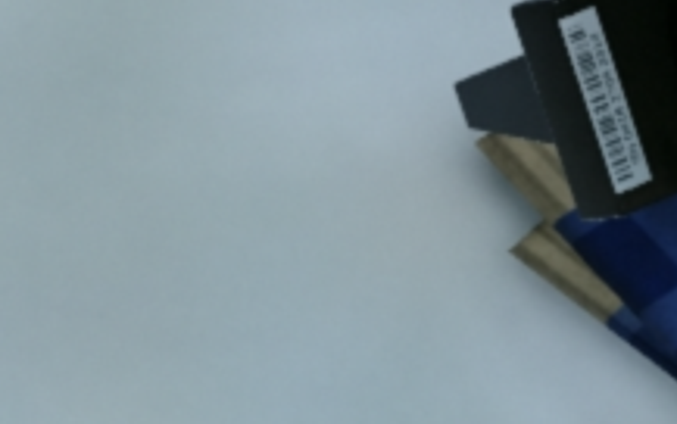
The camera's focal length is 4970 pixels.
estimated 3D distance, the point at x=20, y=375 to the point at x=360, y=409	0.08 m
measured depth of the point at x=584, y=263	1.20 m
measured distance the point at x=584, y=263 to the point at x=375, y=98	0.08 m
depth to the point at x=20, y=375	1.20 m
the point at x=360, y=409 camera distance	1.19 m
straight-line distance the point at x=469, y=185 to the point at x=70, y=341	0.11 m
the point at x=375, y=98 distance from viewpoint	1.24 m
